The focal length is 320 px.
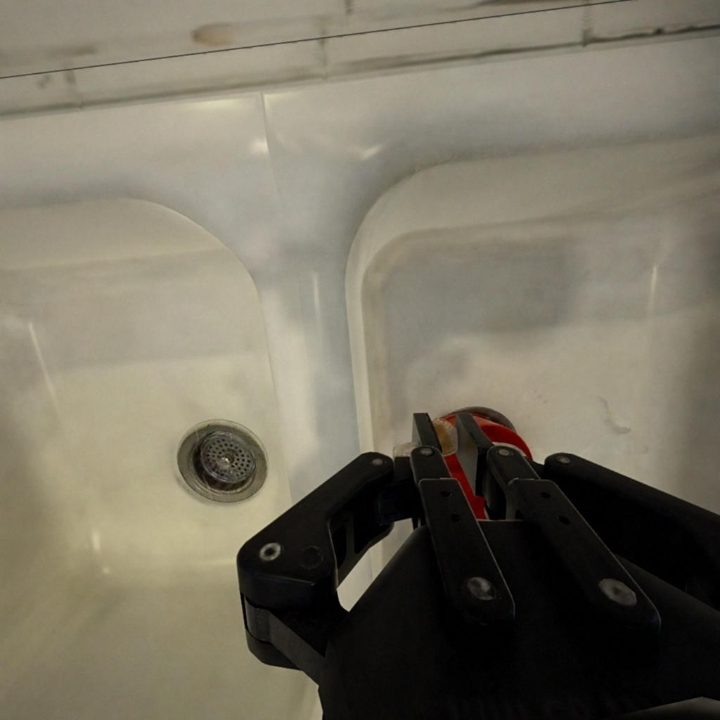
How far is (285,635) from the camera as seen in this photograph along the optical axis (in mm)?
69

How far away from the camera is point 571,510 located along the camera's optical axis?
0.266 ft

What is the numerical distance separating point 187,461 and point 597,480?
0.442 m

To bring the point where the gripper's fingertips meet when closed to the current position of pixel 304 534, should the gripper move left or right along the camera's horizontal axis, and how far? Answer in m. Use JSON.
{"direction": "left", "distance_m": 0.055}

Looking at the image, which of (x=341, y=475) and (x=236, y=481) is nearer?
(x=341, y=475)

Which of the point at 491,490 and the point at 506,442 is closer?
the point at 491,490

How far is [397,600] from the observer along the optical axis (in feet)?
0.217

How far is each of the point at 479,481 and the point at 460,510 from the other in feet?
0.171

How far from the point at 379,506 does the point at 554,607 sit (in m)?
0.056

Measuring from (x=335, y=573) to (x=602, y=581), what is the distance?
2.10 inches

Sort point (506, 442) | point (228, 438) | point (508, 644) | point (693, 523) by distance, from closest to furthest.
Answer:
point (508, 644), point (693, 523), point (506, 442), point (228, 438)

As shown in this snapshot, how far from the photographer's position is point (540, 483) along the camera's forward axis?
0.092 metres

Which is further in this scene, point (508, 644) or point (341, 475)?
point (341, 475)

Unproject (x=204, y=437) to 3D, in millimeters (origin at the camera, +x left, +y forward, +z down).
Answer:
(210, 437, 105)

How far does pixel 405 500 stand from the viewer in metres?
0.112

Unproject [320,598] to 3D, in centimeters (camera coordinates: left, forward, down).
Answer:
(0.8, 7.0, 5.1)

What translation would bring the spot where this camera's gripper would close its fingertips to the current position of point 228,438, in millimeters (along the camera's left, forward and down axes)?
(215, 266, 68)

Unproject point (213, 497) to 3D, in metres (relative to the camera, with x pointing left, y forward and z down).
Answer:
(0.193, 0.426, 0.181)

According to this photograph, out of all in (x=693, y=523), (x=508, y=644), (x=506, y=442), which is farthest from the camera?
(x=506, y=442)

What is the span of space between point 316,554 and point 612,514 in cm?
9.5

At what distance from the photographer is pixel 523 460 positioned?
0.111m

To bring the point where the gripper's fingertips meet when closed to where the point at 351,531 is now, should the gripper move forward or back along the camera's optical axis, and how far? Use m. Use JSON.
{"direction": "back", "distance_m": 0.065}

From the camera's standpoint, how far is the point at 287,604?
70 mm

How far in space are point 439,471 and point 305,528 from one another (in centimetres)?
4.6

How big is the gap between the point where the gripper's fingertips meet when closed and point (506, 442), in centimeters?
26.9

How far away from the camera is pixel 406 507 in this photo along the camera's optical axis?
11.3 centimetres

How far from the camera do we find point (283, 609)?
71 millimetres
